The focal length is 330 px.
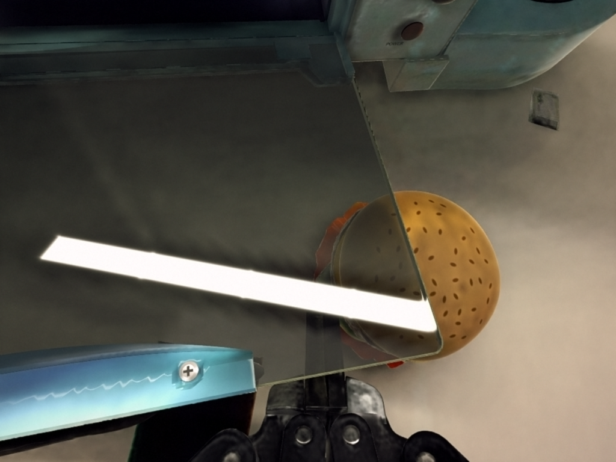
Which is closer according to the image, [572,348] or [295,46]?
[295,46]

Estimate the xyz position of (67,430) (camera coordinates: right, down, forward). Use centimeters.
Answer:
(-7.7, 6.4, 10.7)

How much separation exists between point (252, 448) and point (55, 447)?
0.391ft

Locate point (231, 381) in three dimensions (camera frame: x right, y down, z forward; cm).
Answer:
(-2.0, 4.0, 8.9)

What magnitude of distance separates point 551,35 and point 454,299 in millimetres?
162

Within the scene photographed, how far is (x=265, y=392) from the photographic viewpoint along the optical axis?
16.0cm

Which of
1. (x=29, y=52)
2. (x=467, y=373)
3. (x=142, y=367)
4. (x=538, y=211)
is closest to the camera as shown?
(x=142, y=367)

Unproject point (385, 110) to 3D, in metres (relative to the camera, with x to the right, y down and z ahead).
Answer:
(0.048, -0.074, 0.204)

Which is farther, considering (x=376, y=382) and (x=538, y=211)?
(x=538, y=211)

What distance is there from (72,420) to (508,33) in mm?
239

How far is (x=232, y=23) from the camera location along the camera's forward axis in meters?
0.16

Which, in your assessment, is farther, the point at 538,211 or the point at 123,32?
the point at 538,211

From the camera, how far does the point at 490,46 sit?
17.9 cm

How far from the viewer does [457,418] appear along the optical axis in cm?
16.8

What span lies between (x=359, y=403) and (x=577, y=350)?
157 millimetres

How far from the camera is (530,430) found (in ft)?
0.56

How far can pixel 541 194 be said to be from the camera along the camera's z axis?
0.668 ft

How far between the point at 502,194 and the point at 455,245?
0.10 m

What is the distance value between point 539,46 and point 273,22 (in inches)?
5.69

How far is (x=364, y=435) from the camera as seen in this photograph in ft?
0.29

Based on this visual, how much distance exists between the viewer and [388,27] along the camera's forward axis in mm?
155

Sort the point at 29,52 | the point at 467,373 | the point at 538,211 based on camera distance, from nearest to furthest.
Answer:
1. the point at 29,52
2. the point at 467,373
3. the point at 538,211

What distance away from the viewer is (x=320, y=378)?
103 millimetres
